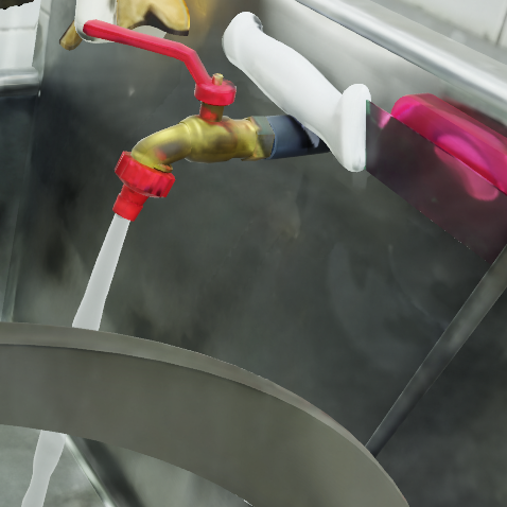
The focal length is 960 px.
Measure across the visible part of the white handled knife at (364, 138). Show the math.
Physical size: about 4.0 cm
Edge pixels: (343, 166), (385, 111)
Apparent size = sqrt((385 - 343)^2 + (166 - 111)^2) = 69 px
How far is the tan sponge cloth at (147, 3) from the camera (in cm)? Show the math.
Physical size: about 5.1 cm
Edge pixels: (116, 0), (187, 9)
Apparent size = sqrt((187 - 116)^2 + (9 - 0)^2) = 72 px
Depth = focal length * physical size / apparent size = 960 * 5.1 / 72 = 68.0 cm
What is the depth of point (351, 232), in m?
0.583
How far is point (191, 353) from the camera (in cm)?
30.2
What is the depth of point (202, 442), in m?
0.318
